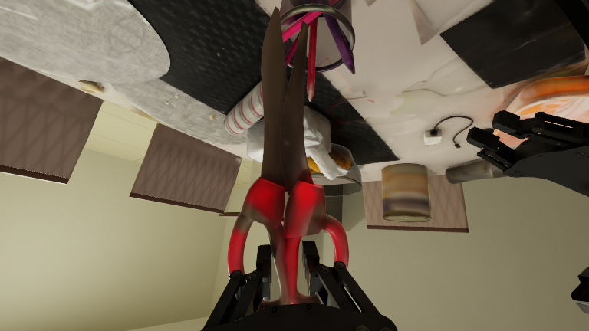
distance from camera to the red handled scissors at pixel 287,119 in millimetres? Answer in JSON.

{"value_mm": 151}

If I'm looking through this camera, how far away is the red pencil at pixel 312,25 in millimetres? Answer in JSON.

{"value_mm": 304}

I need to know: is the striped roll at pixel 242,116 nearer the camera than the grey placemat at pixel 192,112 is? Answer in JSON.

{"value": true}

